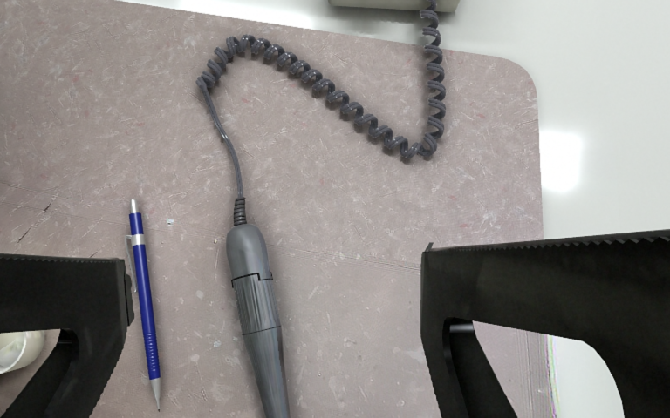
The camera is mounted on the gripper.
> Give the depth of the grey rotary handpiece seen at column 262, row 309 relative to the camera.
about 33.1 cm
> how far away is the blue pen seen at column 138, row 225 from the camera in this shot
about 36.3 cm
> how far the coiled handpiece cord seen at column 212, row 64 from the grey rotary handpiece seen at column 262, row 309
about 20.2 cm
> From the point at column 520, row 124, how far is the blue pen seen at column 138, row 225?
about 31.9 cm
